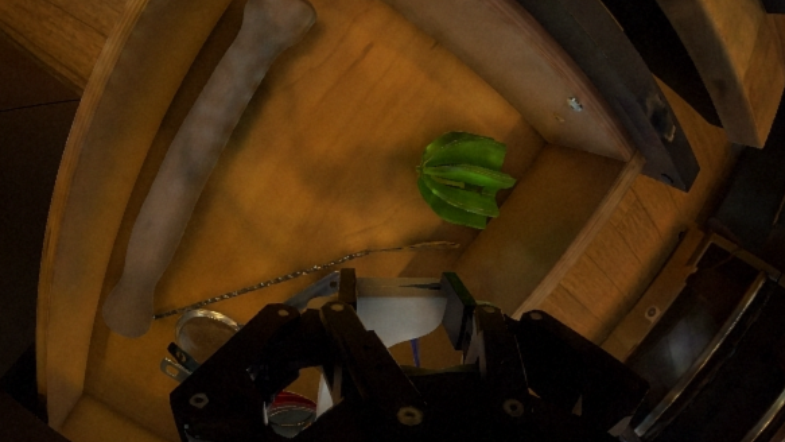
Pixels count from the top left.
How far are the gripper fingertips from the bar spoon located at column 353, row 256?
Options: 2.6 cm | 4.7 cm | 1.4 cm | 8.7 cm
8.7 cm
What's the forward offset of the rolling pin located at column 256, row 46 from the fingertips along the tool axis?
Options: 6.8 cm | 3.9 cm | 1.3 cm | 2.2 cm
3.9 cm
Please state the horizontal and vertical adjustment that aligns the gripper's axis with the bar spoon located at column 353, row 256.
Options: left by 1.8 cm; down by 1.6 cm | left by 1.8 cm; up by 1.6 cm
left by 1.8 cm; down by 1.6 cm
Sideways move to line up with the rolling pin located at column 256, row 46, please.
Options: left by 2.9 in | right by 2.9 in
left by 2.9 in
